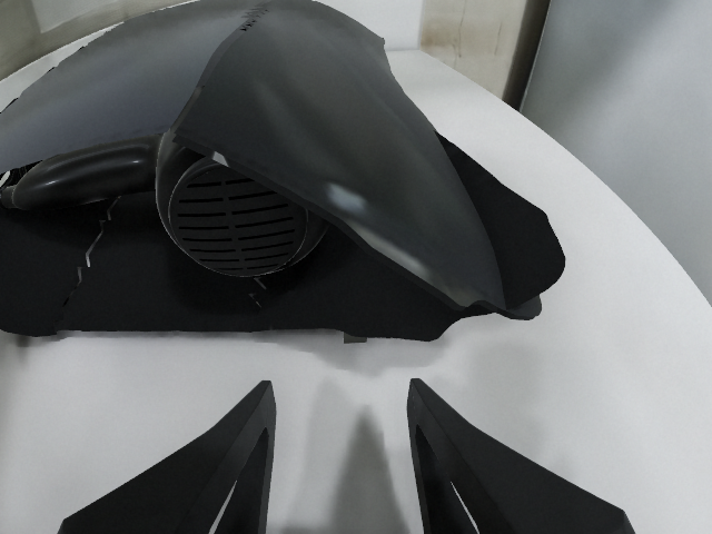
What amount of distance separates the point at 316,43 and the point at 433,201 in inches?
3.97

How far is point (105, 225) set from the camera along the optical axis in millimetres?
192

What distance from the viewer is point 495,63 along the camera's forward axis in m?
0.491

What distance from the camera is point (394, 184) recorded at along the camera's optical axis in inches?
3.93

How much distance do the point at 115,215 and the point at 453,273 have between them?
22.4cm

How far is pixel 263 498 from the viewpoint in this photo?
7.9cm

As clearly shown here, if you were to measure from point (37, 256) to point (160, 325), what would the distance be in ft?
0.373

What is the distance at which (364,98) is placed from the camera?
123mm

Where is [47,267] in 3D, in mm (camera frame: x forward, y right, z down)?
(154, -191, 0)

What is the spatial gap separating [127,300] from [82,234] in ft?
0.251

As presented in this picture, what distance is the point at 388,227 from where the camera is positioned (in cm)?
8.8

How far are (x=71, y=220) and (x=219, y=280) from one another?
0.427ft

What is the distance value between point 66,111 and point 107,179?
6.3cm

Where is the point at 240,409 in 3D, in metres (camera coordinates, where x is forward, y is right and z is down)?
(0.078, -0.029, 0.036)

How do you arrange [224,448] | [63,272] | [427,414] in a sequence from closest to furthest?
[224,448]
[427,414]
[63,272]

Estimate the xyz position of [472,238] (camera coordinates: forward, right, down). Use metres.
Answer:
(0.109, 0.038, -0.009)

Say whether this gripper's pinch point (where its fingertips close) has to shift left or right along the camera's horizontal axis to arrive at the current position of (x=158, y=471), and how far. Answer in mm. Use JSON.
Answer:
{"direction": "left", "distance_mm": 31}

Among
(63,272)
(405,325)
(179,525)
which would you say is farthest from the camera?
(63,272)

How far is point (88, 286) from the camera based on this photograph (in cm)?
16.1

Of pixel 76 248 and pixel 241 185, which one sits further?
pixel 76 248

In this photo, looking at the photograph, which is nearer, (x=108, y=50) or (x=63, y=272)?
(x=108, y=50)

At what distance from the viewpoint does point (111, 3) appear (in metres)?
0.223

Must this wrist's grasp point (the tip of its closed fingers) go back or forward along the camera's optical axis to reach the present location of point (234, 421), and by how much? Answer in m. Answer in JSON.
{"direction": "back", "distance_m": 0.033}

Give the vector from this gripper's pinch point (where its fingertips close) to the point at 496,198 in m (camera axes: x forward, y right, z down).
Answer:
(0.017, 0.058, -0.066)

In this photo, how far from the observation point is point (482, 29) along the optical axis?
0.429m

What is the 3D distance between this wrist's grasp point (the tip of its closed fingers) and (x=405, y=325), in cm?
3.1

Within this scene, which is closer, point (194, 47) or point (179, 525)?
point (179, 525)
